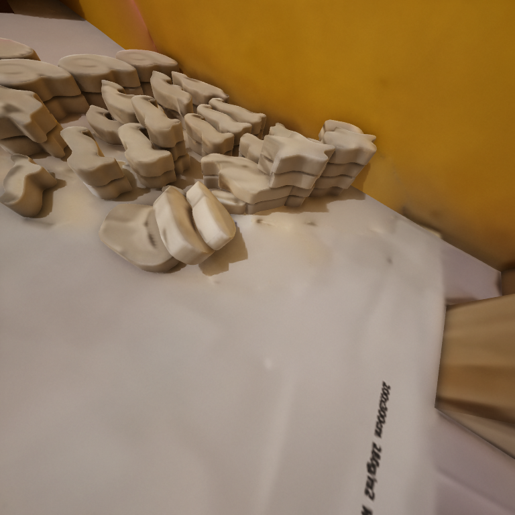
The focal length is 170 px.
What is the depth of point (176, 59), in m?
0.29
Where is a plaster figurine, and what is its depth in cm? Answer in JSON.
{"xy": [308, 158], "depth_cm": 17.5}
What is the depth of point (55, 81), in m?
0.21
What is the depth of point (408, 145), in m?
0.23
